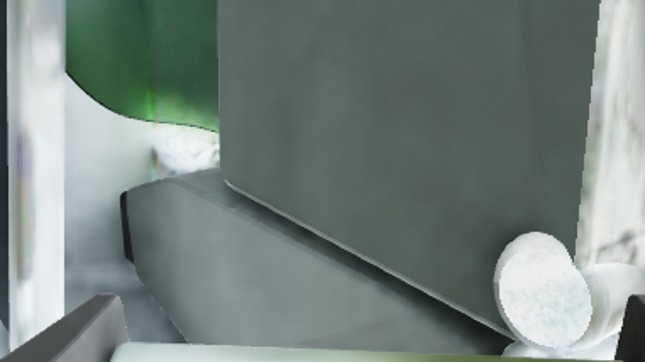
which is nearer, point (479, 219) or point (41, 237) point (479, 219)
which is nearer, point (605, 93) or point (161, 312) point (605, 93)
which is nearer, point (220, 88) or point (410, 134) point (410, 134)
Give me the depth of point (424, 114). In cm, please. ~18cm
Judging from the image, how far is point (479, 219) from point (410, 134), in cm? ~3cm
